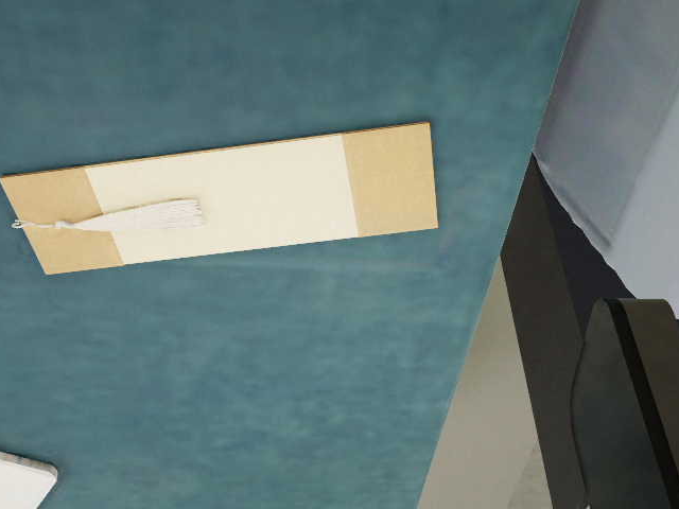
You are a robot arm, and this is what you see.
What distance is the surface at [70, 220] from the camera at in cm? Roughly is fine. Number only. 47
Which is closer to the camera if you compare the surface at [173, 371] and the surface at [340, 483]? surface at [173, 371]
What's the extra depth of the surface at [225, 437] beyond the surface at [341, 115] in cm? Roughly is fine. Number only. 19
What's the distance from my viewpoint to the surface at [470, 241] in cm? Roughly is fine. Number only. 50
